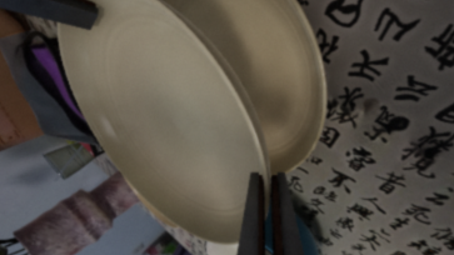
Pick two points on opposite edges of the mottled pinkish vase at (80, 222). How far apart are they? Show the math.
True span ≈ 13.1 cm
Opposite edges: (64, 198), (93, 242)
Span in the image = sqrt((93 - 64)^2 + (242 - 198)^2) = 53 px
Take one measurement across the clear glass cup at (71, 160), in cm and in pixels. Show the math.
True span ≈ 7.2 cm
Opposite edges: (61, 147), (78, 169)
Span in the image = sqrt((78 - 61)^2 + (169 - 147)^2) = 28 px
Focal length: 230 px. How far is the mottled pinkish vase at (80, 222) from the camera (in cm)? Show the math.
Depth = focal length * true span / span in the image = 230 * 13.1 / 53 = 56.8 cm
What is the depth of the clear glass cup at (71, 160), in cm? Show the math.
Depth = focal length * true span / span in the image = 230 * 7.2 / 28 = 59.1 cm
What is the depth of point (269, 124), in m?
0.213
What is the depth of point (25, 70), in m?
0.407
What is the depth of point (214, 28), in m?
0.192
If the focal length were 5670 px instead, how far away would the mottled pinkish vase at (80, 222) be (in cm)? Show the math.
Depth = focal length * true span / span in the image = 5670 * 13.1 / 53 = 1401.5 cm
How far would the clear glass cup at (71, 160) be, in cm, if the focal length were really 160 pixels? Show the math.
Depth = focal length * true span / span in the image = 160 * 7.2 / 28 = 41.1 cm
